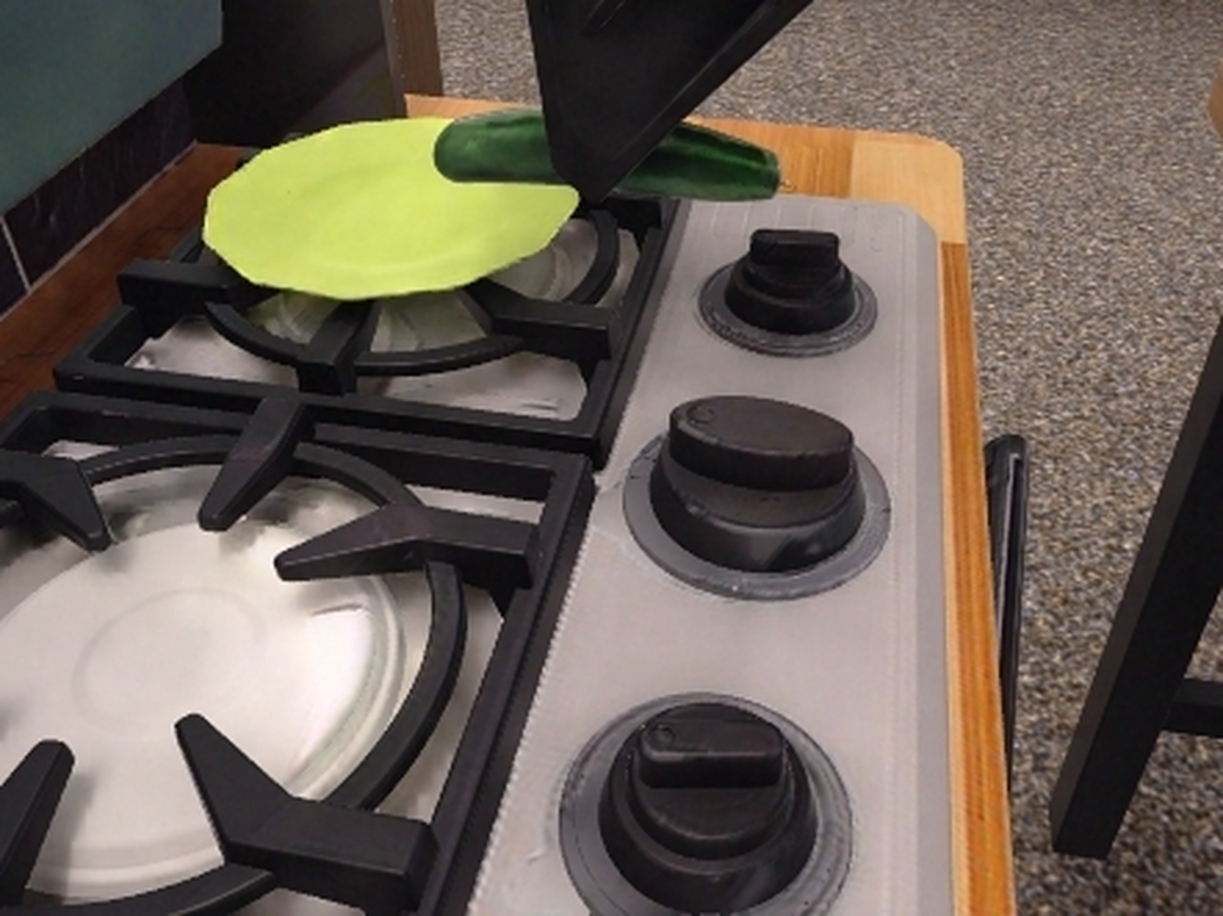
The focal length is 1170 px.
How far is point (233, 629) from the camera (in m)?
0.22
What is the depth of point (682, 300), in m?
0.32
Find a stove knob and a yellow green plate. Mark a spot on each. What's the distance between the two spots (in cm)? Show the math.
Stove knob: pixel (795, 289), depth ≈ 30.3 cm
Yellow green plate: pixel (308, 206), depth ≈ 31.8 cm
Offset in the image plane ≈ 13.3 cm
Depth offset = 31.8 - 30.3 = 1.5 cm
Distance = sqrt(offset in the image plane^2 + depth offset^2) = sqrt(13.3^2 + 1.5^2) = 13.4 cm
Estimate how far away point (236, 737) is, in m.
0.20
